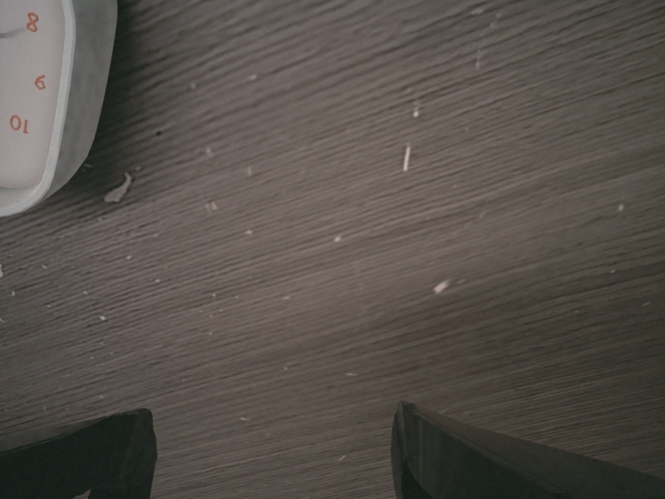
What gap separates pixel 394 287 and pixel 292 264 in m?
0.043

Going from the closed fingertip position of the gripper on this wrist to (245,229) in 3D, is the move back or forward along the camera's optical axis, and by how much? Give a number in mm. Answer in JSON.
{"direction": "forward", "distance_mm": 101}

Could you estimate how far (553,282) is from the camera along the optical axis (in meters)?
0.218

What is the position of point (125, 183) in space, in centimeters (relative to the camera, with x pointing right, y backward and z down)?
(-8.1, -21.2, -2.6)

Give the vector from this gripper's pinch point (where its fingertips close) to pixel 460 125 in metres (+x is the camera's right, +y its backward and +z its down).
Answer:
(0.057, -0.074, -0.084)

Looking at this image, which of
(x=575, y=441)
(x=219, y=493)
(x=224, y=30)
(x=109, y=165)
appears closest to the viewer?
(x=224, y=30)

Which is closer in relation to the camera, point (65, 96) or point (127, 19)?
point (65, 96)

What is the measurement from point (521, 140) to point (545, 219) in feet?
0.110

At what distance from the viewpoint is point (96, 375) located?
0.263m

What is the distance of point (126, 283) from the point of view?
0.772ft

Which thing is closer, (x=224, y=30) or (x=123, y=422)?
(x=123, y=422)

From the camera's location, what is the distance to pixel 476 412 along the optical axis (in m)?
0.255

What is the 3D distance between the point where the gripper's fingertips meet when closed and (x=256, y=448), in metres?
0.177

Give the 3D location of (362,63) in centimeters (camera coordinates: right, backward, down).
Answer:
(1.0, -18.3, -6.3)

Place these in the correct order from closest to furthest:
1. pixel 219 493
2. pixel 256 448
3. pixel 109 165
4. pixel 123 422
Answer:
pixel 123 422 < pixel 109 165 < pixel 256 448 < pixel 219 493

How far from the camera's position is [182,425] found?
27.6 cm

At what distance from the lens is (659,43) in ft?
0.568

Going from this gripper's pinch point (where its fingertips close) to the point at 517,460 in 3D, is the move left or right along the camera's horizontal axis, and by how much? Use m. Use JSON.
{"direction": "right", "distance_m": 0.032}

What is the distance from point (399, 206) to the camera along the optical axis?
0.680ft

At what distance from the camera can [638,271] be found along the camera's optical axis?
0.213 meters

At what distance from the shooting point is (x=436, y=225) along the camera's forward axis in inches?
8.27

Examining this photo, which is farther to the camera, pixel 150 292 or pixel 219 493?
pixel 219 493

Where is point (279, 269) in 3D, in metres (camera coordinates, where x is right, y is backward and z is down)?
(-0.022, -0.225, 0.008)

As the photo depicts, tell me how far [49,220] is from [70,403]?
104mm

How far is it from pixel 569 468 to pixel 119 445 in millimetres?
75

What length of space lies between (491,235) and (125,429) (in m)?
0.155

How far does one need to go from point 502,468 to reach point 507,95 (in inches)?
6.19
